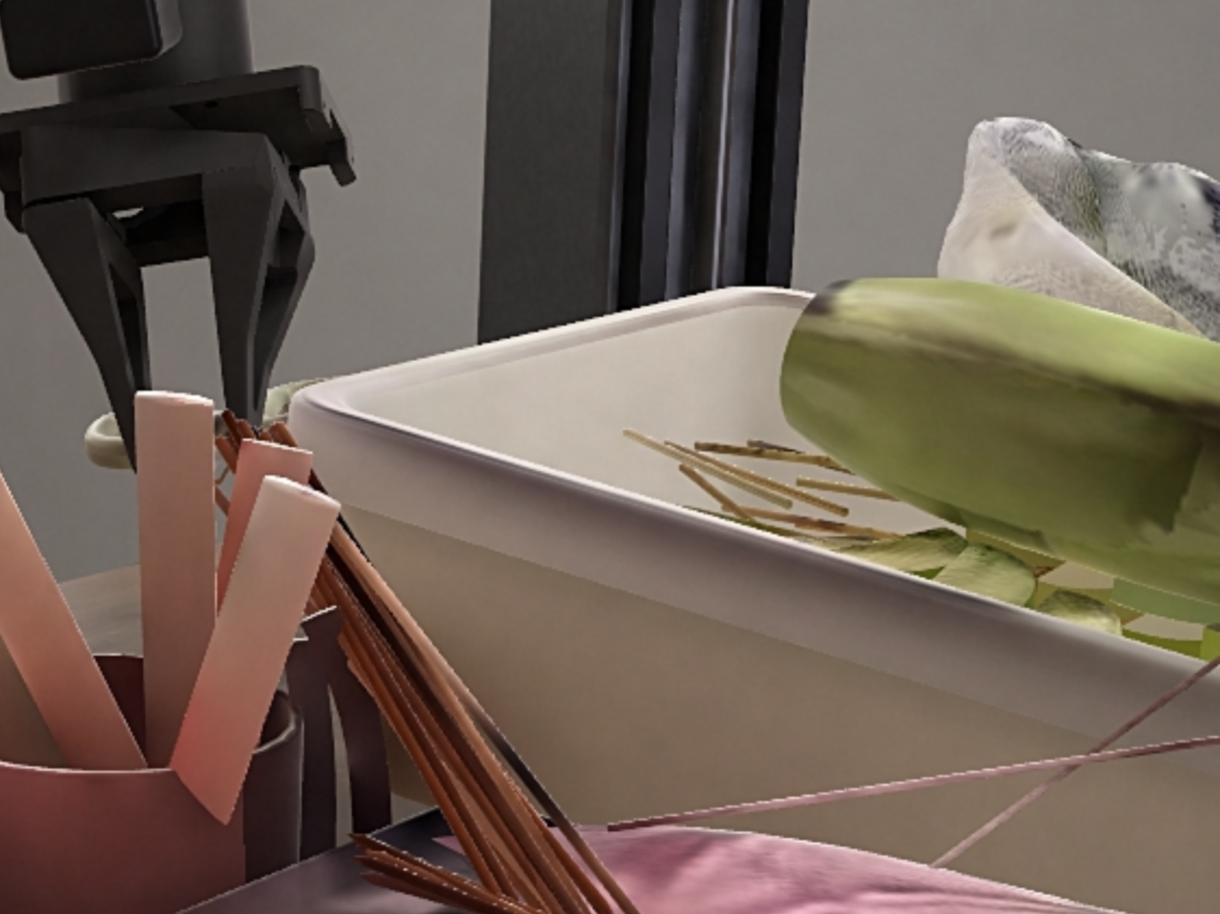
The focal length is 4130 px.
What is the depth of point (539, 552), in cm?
105.9
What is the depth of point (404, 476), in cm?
108.2
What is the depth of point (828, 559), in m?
1.007
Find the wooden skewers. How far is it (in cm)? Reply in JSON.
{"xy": [409, 678], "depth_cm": 90.5}
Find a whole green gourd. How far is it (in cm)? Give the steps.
Position in the image: (958, 387)
Edge pixels: (985, 535), (1053, 297)
Size in pixels = sqrt((1053 - 985)^2 + (535 - 297)^2) = 248 px
True size ≈ 6.3 cm
Distance from the camera = focal length * true size / size in pixels = 4130 * 6.3 / 248 = 104.9 cm
